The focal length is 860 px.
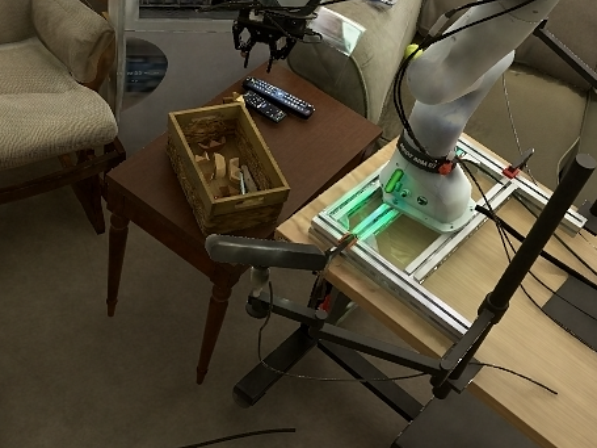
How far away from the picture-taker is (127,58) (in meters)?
2.34

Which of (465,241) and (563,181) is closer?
(563,181)

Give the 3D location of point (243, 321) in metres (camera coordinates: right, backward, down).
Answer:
(-0.163, -2.529, 0.286)

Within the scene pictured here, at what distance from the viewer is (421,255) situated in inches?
70.77

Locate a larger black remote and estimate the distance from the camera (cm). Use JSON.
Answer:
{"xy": [303, 113], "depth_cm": 227.7}

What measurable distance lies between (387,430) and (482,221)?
761 millimetres

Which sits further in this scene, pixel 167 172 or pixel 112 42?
pixel 112 42

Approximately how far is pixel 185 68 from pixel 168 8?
17.3cm

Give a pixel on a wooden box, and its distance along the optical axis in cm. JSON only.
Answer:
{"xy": [236, 114], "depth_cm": 212.2}

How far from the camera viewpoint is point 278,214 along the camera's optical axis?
6.589ft

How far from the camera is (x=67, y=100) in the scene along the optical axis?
90.62 inches

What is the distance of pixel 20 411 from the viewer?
2.19 meters

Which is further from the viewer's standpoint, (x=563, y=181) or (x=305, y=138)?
(x=305, y=138)

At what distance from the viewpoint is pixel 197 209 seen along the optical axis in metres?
1.98

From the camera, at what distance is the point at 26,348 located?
7.597 ft

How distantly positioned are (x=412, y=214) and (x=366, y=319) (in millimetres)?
836

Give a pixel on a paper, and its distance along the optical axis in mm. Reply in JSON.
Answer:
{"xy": [348, 34], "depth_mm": 2383}

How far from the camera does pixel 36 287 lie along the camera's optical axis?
245.6 cm

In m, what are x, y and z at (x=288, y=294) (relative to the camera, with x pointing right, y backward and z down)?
(-0.033, -2.629, 0.217)

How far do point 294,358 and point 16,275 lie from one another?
0.85 metres
